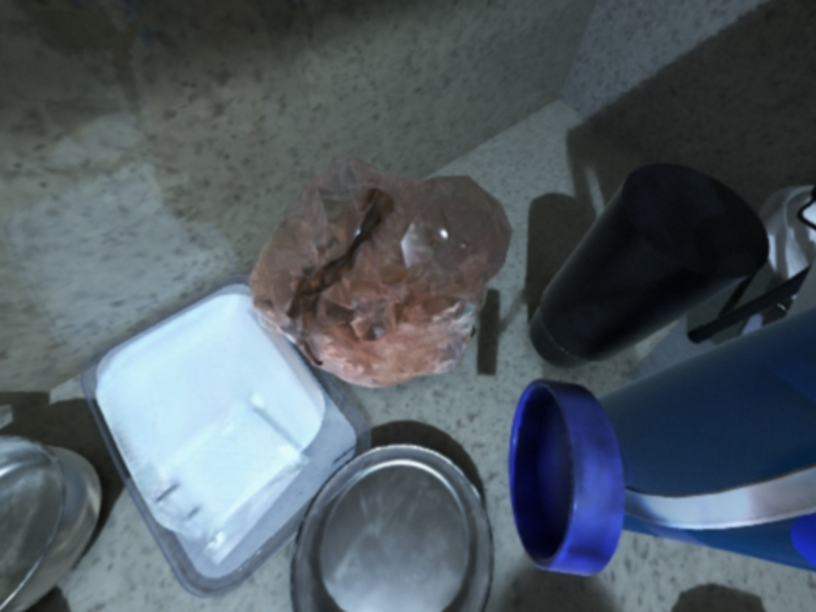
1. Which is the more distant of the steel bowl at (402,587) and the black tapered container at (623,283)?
steel bowl
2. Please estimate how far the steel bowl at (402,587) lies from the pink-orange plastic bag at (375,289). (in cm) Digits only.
21.0
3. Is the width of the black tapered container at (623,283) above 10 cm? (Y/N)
N.
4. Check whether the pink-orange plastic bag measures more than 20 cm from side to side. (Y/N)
N.
